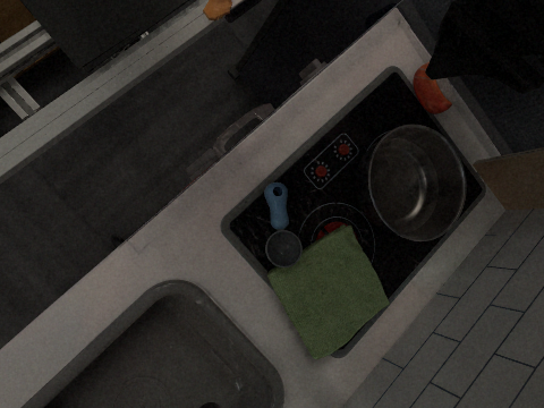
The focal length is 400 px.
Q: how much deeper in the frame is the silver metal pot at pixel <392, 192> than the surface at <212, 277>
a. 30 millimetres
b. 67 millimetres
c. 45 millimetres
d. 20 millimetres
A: b. 67 millimetres
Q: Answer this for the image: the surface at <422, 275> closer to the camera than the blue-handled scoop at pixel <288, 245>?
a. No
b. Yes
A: a. No
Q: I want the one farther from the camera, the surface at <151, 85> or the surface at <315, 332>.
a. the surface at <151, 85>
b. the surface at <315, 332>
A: a. the surface at <151, 85>
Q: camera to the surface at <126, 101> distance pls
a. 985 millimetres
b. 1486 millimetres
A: a. 985 millimetres
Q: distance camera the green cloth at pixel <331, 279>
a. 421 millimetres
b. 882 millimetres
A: a. 421 millimetres
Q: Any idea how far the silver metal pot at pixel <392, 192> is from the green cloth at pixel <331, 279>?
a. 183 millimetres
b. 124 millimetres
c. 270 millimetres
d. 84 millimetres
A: b. 124 millimetres
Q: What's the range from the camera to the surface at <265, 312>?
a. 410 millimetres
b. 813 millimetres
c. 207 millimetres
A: a. 410 millimetres
